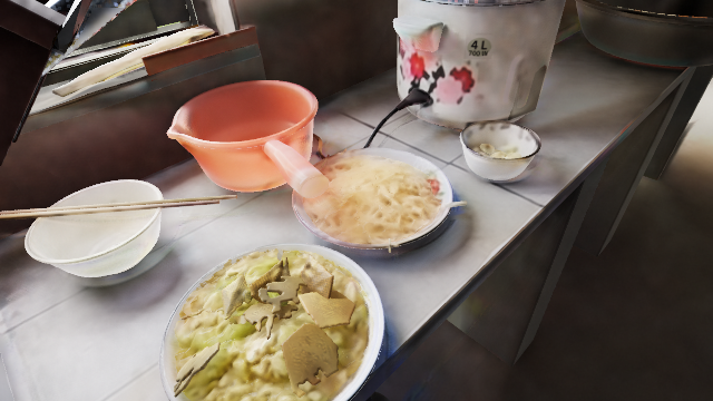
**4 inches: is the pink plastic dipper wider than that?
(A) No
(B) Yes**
B

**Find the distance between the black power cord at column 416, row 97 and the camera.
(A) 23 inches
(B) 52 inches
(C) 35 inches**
A

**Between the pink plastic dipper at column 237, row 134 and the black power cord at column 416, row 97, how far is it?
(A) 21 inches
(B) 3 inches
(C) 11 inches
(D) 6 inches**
C

